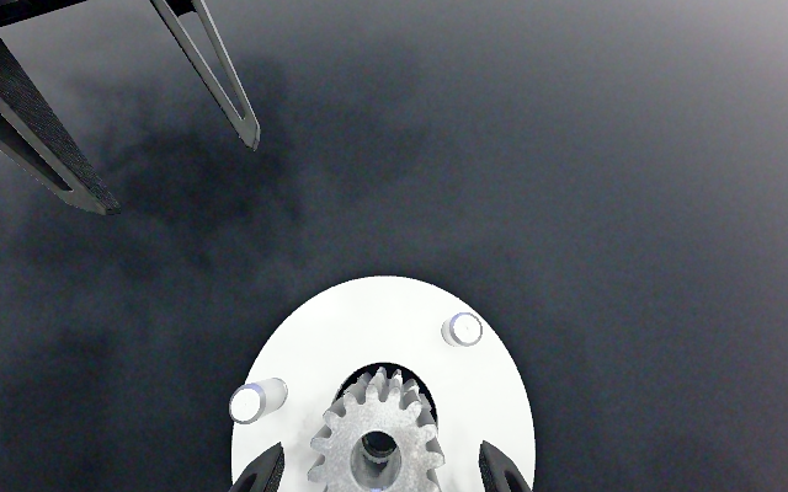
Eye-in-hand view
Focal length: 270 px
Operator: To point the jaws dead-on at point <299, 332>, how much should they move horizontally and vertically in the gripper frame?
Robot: 1.7 in to the left / 0.3 in up
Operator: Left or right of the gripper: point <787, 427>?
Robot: Right
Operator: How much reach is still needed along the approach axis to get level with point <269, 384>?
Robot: 1.1 in
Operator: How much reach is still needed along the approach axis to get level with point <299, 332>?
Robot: 2.1 in
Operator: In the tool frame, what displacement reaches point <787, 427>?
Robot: 7.5 in to the right / 1.2 in down / 1.3 in forward
